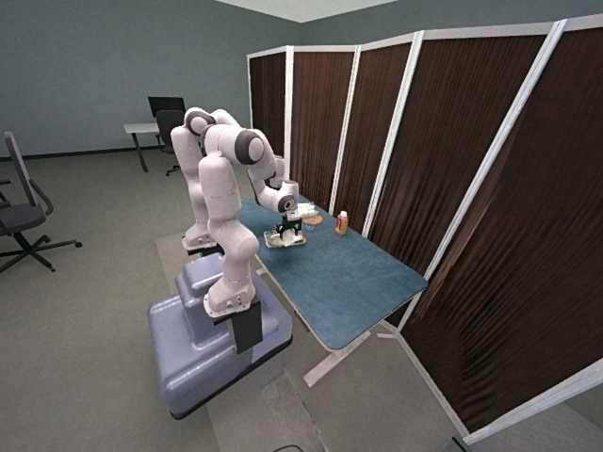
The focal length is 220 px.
[INFO] the spot at pixel (274, 88) depth (m): 1.84
[INFO] the spot at pixel (297, 139) ↔ the spot at pixel (512, 178) distance (m): 1.39
[INFO] the spot at pixel (297, 139) depth from viewpoint (m): 1.82
